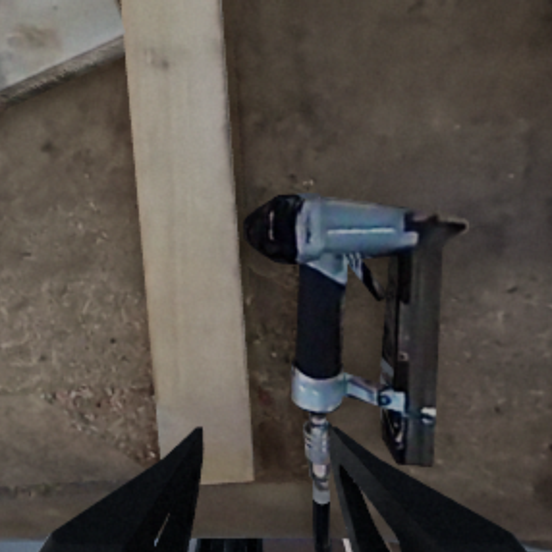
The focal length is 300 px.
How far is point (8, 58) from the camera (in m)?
0.233
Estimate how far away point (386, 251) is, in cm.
22.0
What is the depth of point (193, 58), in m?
0.231
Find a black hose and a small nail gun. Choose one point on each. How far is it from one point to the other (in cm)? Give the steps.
Black hose: at (323, 543), depth ≈ 26.0 cm
Small nail gun: at (309, 232), depth ≈ 20.8 cm
Gap in the image plane ≈ 26.0 cm
Depth gap = 26.0 - 20.8 = 5.2 cm
Distance = √(gap in the image plane² + depth gap²) = √(26.0² + 5.2²) = 26.5 cm
